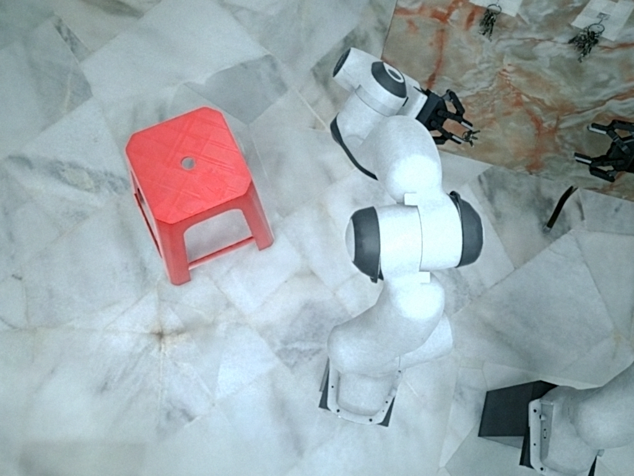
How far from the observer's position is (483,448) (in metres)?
2.092

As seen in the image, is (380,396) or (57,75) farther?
(57,75)

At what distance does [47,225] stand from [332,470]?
1.163 meters

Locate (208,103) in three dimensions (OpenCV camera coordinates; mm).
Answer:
(-368, -454, 2343)

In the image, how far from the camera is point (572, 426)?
1533 millimetres

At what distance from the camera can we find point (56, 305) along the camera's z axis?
6.962ft

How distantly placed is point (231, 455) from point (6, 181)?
1.125 metres

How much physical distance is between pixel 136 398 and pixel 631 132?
1517 millimetres

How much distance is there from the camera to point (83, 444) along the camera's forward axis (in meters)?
2.016

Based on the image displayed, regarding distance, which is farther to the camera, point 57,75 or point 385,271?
point 57,75

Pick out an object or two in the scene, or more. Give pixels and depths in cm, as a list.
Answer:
- red plastic stool (210, 151): 182.1 cm

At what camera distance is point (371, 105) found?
1.340m

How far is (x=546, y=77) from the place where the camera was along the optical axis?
1.665 m

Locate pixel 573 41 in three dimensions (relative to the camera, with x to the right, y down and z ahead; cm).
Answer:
(56.2, -43.1, 151.6)

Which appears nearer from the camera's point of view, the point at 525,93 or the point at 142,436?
the point at 525,93

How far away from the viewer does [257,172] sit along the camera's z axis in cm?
228.7

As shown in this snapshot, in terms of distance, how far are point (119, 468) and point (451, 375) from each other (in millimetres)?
1028

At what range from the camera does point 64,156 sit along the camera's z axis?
2.256 metres
